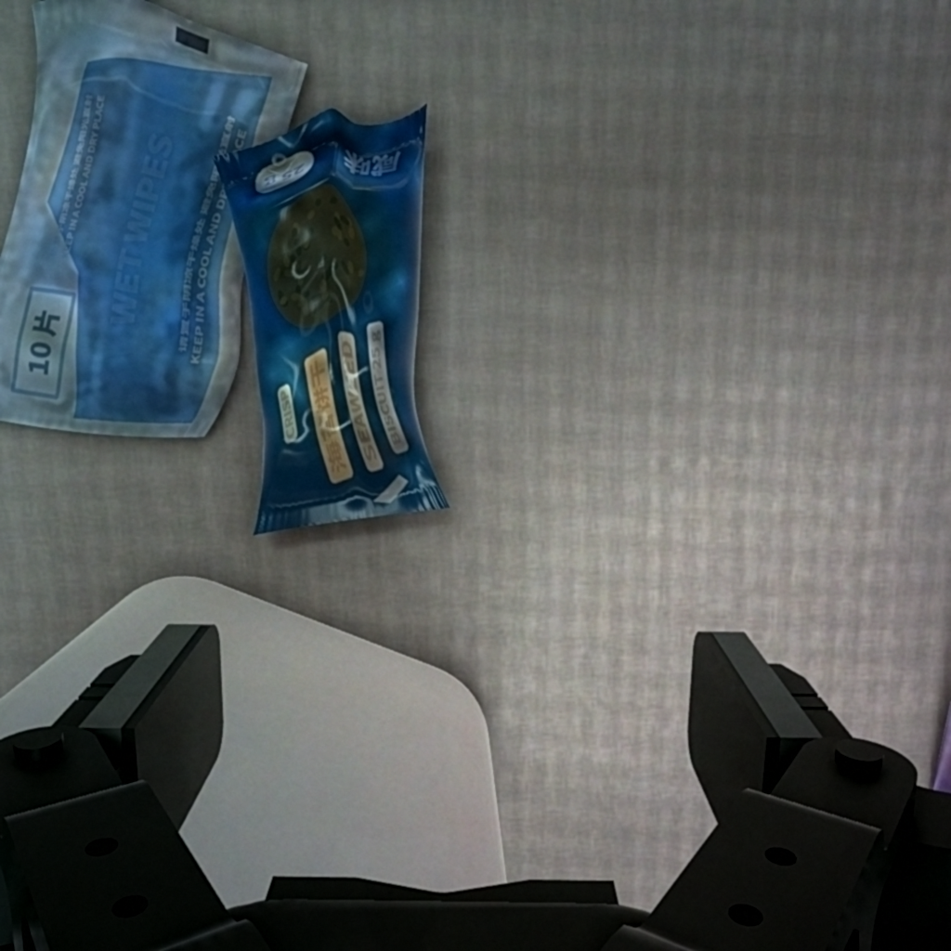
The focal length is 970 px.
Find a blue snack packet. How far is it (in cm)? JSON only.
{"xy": [346, 307], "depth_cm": 27.2}
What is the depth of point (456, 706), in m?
0.297
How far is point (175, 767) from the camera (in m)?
0.130
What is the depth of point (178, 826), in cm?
13.1
